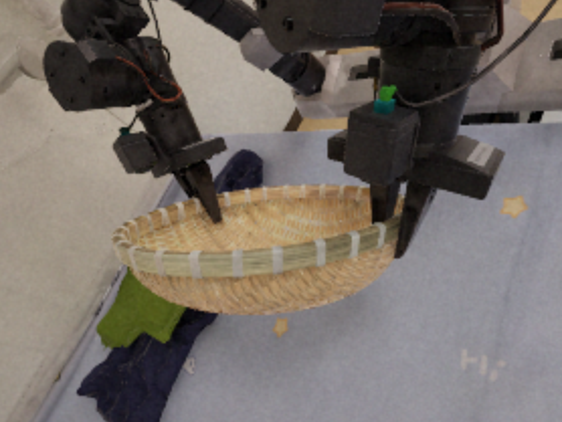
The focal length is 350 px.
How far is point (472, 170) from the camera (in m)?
0.20
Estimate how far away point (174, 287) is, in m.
0.24
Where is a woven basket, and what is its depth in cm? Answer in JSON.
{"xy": [239, 289], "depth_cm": 23.2}
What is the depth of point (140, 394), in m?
0.76
